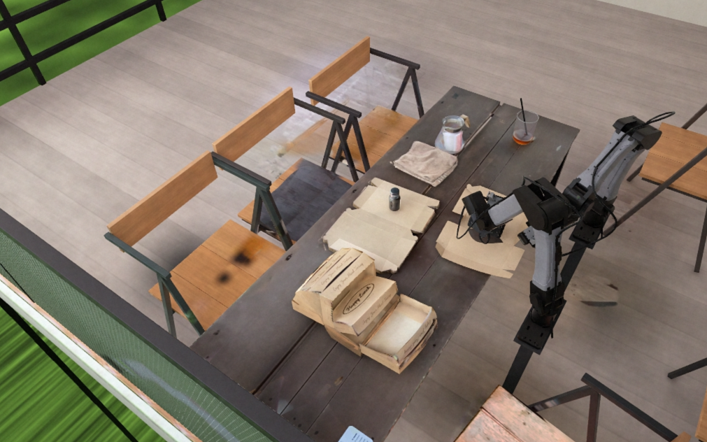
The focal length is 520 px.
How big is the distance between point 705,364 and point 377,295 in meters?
1.390

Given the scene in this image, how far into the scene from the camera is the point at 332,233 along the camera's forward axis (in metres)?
1.757

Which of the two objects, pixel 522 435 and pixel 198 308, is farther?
pixel 198 308

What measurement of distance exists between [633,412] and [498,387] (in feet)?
1.430

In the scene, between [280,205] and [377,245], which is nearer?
[377,245]

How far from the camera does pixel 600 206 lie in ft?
5.377

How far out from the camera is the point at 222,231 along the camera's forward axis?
2.117 meters

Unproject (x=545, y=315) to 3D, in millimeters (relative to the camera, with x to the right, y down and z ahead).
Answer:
(540, 266, 1448)

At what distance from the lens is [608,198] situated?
1.615 m

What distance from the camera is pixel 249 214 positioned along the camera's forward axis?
2.208m

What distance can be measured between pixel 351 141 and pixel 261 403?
5.455 feet

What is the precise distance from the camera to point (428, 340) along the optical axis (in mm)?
1440

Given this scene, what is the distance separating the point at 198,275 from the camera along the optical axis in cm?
197.0

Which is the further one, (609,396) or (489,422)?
(489,422)

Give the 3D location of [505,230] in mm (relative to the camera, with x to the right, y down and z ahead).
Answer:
(521, 32, 1768)

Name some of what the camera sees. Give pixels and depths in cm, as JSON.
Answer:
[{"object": "wooden chair", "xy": [508, 424], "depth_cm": 156.8}, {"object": "cardboard box", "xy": [368, 316], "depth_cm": 139.0}]

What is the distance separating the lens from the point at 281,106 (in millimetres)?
2157

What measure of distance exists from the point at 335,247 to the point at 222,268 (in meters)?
0.533
